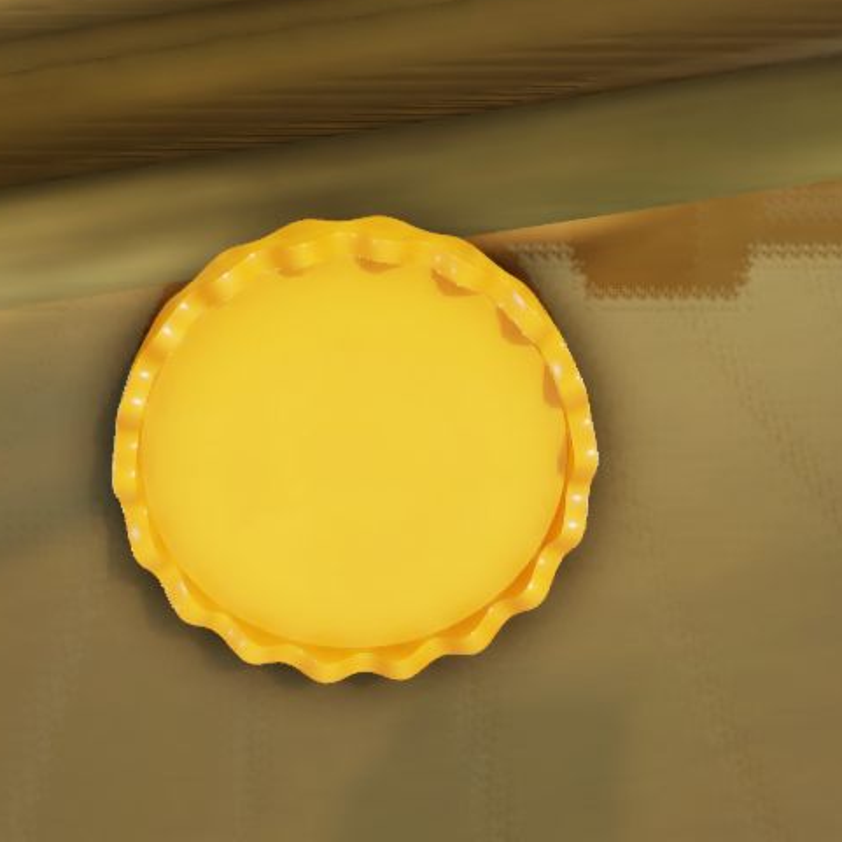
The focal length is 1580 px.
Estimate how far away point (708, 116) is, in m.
0.106
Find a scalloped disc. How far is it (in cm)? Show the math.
Position in the image: (370, 421)
Endpoints: (124, 387), (586, 511)
Size in pixels = √((586 - 124)² + (511 - 387)²) = 478 px
True size ≈ 3.2 cm
Distance = focal length · true size / size in pixels = 1580 · 3.2 / 478 = 10.6 cm
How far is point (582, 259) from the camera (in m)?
0.107
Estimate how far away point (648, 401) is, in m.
0.110
